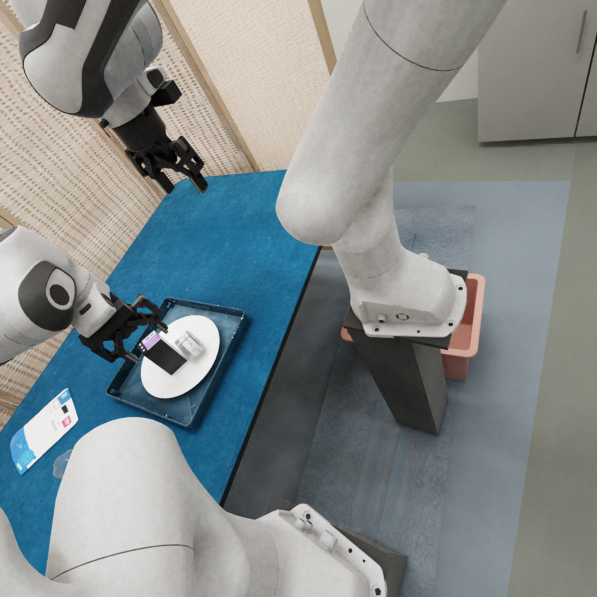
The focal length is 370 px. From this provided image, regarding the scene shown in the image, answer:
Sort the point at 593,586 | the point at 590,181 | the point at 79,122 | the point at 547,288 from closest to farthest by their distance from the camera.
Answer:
the point at 593,586 < the point at 79,122 < the point at 547,288 < the point at 590,181

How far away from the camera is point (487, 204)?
1685 mm

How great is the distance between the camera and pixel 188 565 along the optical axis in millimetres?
299

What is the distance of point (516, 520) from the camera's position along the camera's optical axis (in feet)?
3.392

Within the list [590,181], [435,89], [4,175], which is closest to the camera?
[435,89]

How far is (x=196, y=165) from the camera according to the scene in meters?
0.632

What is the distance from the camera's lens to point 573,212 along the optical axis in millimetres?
1501

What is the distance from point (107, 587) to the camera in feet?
0.819

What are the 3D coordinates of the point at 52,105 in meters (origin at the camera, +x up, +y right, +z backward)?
(0.229, -0.292, -0.440)

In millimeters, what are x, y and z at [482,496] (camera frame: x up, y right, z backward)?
(-584, 540, -1091)

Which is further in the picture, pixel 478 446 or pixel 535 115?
pixel 535 115

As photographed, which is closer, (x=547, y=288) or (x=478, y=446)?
(x=478, y=446)

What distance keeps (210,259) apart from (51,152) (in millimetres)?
689

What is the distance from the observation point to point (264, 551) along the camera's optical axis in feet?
1.371

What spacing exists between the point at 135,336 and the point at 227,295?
0.275m

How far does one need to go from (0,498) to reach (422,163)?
2.131 metres

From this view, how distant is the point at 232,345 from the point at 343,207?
18.75 inches

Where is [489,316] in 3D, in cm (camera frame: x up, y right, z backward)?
(-6.9, 71.4, -138.7)

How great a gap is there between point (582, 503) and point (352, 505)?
2.085 feet

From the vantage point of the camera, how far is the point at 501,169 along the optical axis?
5.804 feet

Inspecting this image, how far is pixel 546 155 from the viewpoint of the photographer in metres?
1.715

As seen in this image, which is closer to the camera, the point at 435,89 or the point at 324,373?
the point at 435,89

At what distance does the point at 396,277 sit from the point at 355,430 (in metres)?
0.862
